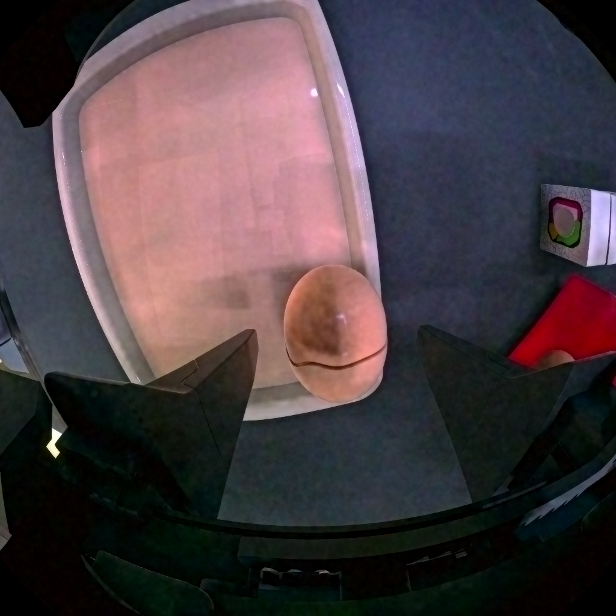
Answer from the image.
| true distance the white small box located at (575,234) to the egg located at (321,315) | 133 mm |
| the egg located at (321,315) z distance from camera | 89 mm |
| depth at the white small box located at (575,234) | 84 mm |
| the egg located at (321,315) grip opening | 37 mm |
